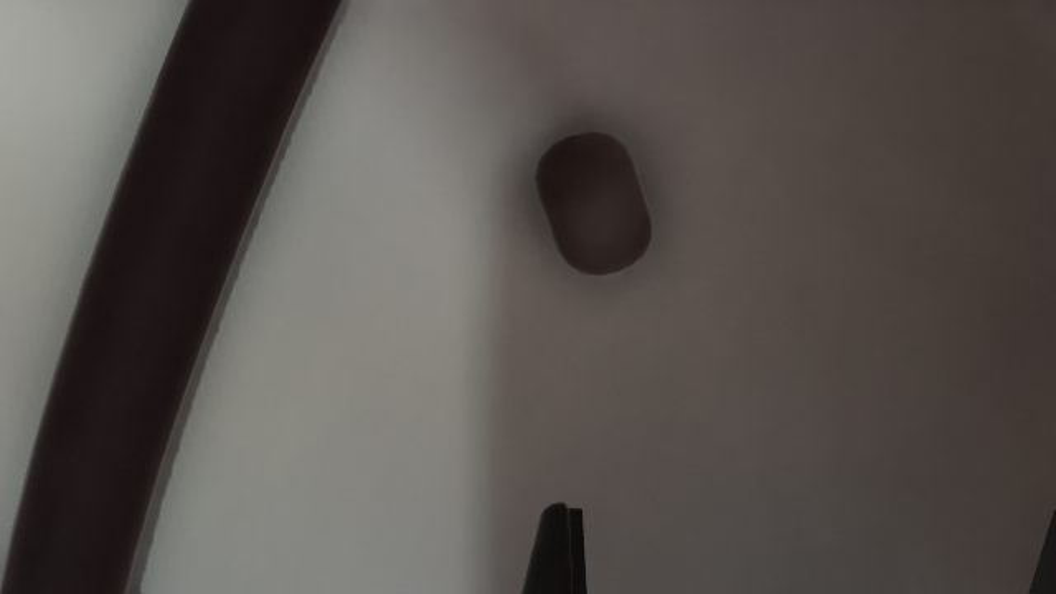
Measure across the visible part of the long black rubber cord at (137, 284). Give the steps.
True size ≈ 1.6 cm
Opposite edges: (87, 266), (215, 313)
Size in pixels = √((215 - 87)² + (313 - 266)²) = 136 px
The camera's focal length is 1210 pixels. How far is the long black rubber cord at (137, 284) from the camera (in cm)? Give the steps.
Depth = focal length × true size / size in pixels = 1210 × 1.6 / 136 = 14.2 cm
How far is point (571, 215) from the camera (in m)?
0.144
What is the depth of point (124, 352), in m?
0.141
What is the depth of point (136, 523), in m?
0.153
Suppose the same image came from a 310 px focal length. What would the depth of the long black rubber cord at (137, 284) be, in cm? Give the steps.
Depth = focal length × true size / size in pixels = 310 × 1.6 / 136 = 3.6 cm
